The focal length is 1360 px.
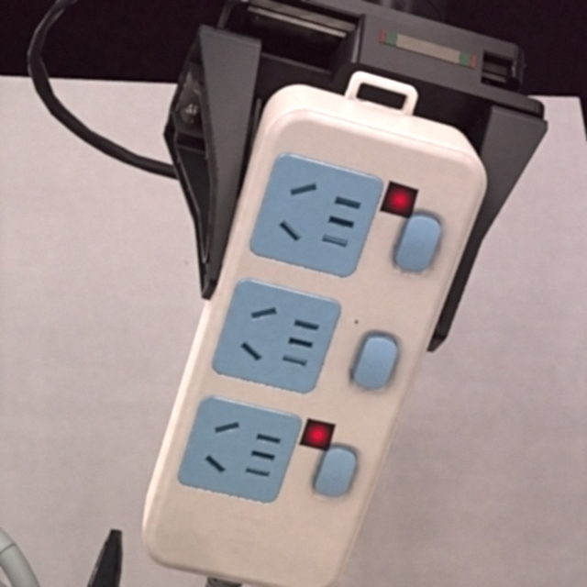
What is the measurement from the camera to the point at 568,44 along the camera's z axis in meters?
1.69

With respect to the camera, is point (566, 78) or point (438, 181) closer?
point (438, 181)

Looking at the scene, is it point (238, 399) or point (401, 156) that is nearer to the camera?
point (401, 156)

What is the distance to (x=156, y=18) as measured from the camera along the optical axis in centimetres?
166.5

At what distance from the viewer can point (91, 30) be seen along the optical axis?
167.7 centimetres

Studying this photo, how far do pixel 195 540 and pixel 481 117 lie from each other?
17.0 centimetres

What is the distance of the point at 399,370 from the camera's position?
1.431 feet

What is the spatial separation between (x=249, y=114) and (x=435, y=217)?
0.07 m

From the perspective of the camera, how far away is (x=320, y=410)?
1.441 feet

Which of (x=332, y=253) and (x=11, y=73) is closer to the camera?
(x=332, y=253)

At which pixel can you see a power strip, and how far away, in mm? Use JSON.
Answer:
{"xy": [358, 230], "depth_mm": 416}

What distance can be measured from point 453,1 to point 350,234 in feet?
4.19

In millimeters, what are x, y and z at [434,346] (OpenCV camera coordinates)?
(46, 17, 443)

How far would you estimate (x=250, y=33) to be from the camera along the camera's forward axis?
465mm

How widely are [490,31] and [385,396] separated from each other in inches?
50.93

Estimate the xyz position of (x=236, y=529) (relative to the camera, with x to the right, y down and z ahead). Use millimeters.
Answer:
(-19, 79, 454)

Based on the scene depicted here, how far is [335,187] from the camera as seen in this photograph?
41.0cm

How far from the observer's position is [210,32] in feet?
1.40
